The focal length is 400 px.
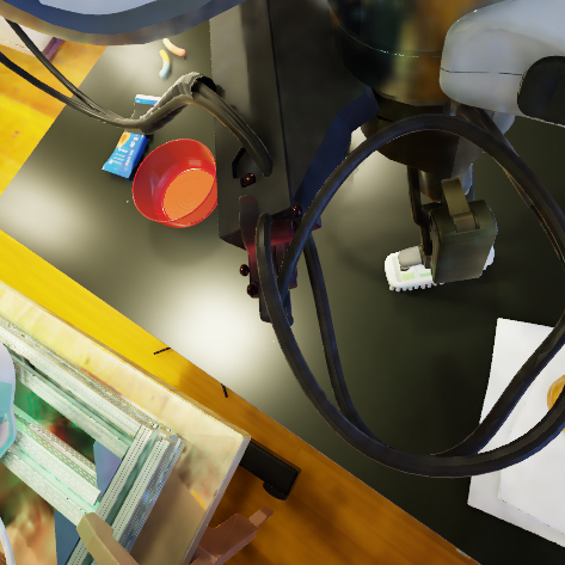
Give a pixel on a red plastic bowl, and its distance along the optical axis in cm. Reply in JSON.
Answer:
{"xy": [167, 188], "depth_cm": 57.3}

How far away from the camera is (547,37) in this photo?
0.10 meters

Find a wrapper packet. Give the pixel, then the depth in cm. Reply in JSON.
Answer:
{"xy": [133, 142], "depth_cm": 60.0}

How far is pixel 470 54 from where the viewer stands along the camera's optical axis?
0.12 m

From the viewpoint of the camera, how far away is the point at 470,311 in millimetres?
422

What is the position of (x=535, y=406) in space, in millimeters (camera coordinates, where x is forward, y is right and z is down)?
(376, 235, 115)

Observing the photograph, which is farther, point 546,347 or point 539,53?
point 546,347

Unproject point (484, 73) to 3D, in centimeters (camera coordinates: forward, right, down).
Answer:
(12.1, 6.2, -6.4)

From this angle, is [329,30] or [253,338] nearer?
[329,30]

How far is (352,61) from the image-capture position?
0.482 feet

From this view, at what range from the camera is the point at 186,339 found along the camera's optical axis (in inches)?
19.71

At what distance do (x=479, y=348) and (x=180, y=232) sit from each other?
391 mm

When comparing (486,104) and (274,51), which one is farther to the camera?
(274,51)

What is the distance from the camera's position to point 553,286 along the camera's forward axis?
1.337ft

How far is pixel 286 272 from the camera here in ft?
0.45

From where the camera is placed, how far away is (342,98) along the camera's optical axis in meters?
0.15

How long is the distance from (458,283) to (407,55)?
0.35 metres

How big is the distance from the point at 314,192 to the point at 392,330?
1.048 ft

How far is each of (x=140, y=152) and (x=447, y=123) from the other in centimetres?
56.1
